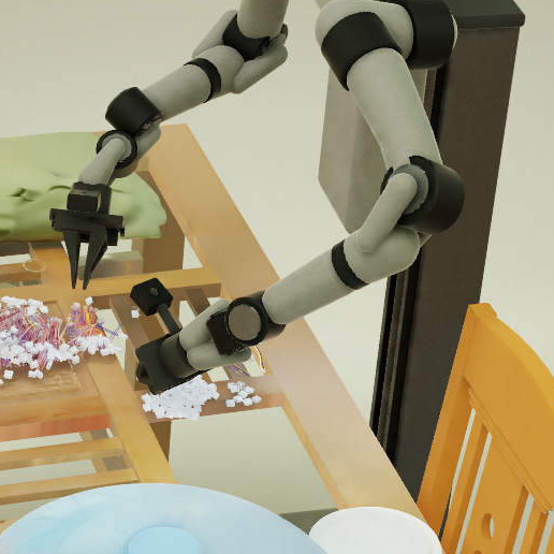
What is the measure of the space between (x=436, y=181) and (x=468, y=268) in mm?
599

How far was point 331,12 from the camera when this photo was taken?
126.94 inches

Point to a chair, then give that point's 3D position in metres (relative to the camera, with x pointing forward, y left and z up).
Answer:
[520,419], at (3.058, -0.292, -0.171)

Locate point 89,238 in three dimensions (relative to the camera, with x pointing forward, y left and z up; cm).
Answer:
(350.2, 25.8, 5.2)

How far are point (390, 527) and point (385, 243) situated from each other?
0.357 metres

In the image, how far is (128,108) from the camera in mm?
3549

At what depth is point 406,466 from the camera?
3836 mm

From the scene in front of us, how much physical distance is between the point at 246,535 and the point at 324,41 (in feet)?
2.167

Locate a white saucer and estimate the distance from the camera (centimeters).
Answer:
(369, 547), 313.0 centimeters

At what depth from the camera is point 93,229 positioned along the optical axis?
3505 mm

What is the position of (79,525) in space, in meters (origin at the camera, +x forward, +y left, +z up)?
(2.949, 0.228, -0.288)

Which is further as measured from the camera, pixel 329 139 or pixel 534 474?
pixel 329 139

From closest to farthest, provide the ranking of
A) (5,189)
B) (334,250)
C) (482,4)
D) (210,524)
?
(210,524) < (334,250) < (482,4) < (5,189)

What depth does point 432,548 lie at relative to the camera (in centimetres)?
314.6

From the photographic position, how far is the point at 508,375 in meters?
3.086

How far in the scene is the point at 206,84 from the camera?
366.5 centimetres

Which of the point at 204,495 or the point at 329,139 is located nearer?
the point at 204,495

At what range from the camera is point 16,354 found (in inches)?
135.84

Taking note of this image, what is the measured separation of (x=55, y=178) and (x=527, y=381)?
1032mm
